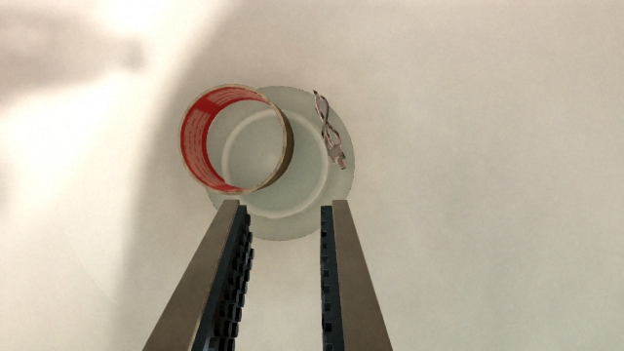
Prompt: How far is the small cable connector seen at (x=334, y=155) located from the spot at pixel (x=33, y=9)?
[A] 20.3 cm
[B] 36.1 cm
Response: A

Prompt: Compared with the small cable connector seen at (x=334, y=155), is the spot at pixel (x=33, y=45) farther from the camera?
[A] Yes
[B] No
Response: B

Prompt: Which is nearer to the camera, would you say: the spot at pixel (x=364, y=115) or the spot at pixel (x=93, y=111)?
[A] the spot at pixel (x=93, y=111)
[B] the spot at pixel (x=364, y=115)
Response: A

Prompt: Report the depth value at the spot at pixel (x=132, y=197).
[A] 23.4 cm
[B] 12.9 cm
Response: A

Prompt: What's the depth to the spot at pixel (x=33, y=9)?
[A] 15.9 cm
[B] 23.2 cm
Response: A

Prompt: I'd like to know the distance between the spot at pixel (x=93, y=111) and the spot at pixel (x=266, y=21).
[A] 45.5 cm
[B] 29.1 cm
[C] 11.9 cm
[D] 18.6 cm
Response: C

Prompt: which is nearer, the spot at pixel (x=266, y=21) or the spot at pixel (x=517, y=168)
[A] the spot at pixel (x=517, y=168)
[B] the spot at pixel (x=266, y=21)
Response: A

